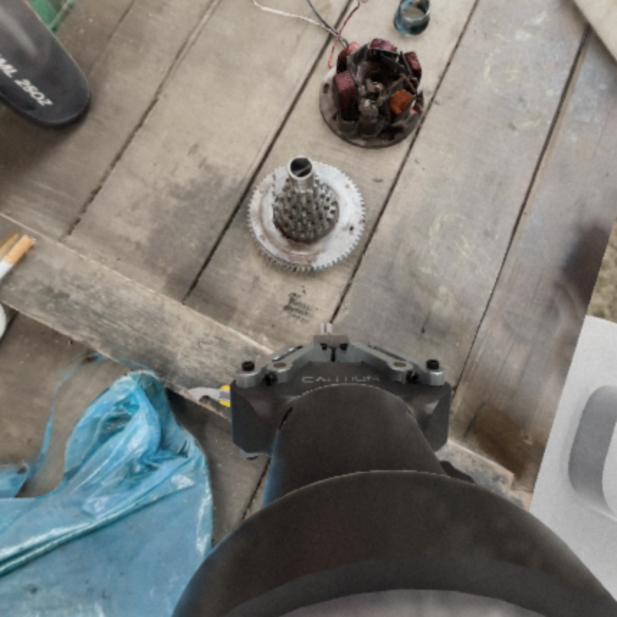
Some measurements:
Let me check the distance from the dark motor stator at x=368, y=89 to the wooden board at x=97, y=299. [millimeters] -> 332 millimeters
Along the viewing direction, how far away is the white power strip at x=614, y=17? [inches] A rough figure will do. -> 11 inches
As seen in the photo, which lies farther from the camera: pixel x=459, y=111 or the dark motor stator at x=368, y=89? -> pixel x=459, y=111
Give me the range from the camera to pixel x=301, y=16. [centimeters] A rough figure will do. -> 32 centimeters
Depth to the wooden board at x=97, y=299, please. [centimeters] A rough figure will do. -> 27 centimeters
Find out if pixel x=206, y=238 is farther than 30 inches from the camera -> no
